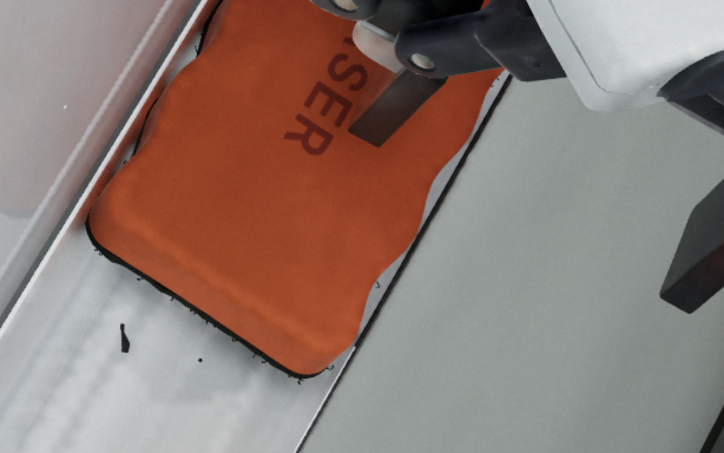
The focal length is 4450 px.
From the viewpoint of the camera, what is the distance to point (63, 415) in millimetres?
868

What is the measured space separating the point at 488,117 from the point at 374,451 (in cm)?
39.4

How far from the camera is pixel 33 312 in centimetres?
85.0

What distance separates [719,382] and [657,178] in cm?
27.4

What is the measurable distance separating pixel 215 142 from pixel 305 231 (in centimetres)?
2.4

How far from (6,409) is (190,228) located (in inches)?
2.03

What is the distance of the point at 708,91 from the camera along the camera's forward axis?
0.649 metres

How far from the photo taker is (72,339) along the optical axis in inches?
34.32

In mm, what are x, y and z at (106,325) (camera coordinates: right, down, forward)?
(-50, 19, 877)

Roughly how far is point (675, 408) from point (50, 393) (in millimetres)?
832

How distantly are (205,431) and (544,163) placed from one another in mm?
473

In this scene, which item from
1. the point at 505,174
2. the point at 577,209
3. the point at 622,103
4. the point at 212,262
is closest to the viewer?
the point at 622,103

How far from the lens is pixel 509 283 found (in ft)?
4.423

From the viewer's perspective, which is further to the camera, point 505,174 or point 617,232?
point 617,232

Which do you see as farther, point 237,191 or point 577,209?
point 577,209

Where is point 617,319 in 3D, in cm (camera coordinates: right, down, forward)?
(8.7, 3.1, 151.6)

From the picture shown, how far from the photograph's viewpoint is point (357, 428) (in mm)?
1245

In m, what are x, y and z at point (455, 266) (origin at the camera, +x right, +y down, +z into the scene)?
(0.027, 0.011, 1.277)

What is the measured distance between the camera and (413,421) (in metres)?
1.303

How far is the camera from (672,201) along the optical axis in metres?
1.525

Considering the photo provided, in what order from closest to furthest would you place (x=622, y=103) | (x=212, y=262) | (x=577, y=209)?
(x=622, y=103) < (x=212, y=262) < (x=577, y=209)

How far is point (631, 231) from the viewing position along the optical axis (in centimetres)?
148.2

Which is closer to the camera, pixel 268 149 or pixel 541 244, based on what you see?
pixel 268 149
